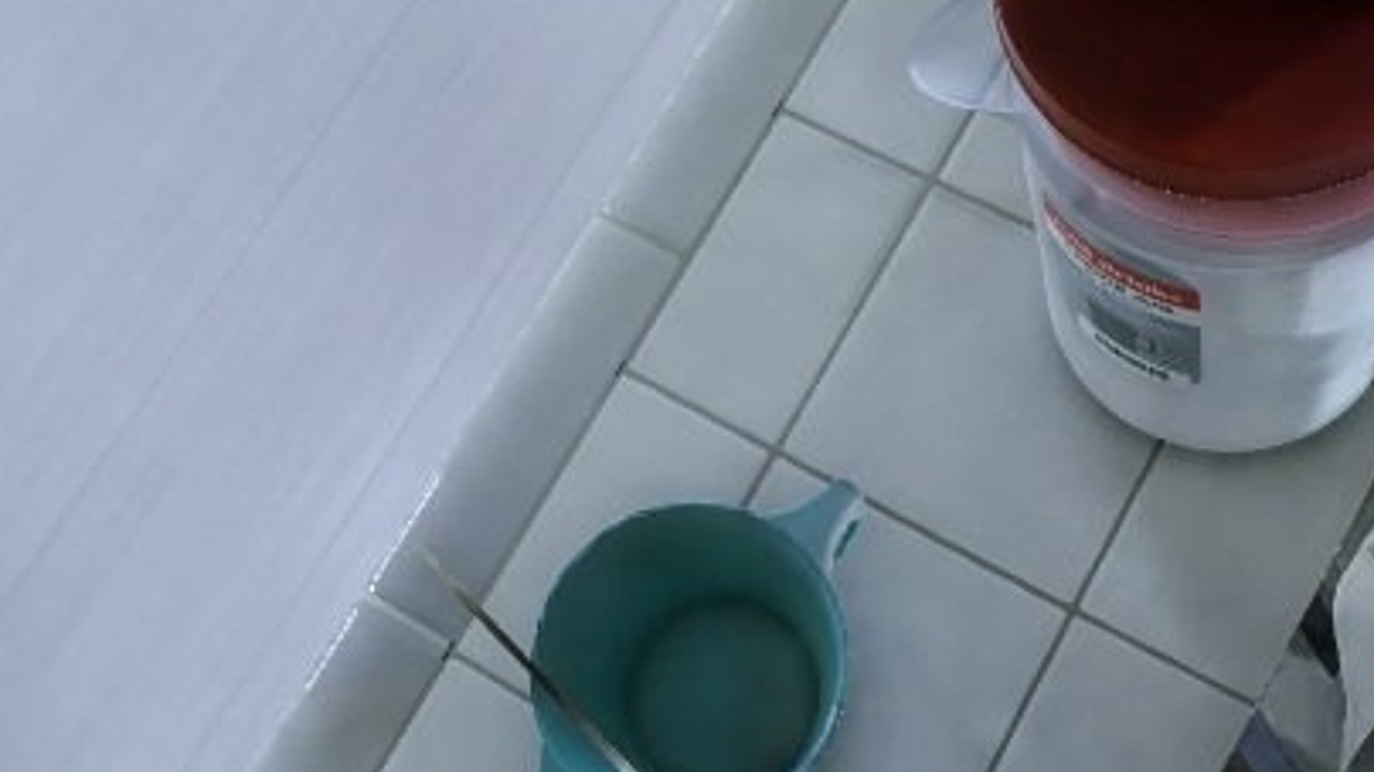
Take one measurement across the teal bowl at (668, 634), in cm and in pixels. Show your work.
Real size: about 8.8 cm
Edge pixels: (636, 513), (836, 725)
Size in pixels = sqrt((836 - 636)^2 + (725 - 513)^2) = 291 px
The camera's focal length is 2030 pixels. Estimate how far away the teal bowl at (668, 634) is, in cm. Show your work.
Depth = focal length * real size / size in pixels = 2030 * 8.8 / 291 = 61.4 cm
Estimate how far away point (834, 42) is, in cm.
74.2
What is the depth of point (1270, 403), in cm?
60.1
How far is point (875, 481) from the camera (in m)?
0.675
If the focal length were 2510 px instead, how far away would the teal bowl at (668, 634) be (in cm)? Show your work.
Depth = focal length * real size / size in pixels = 2510 * 8.8 / 291 = 75.9 cm
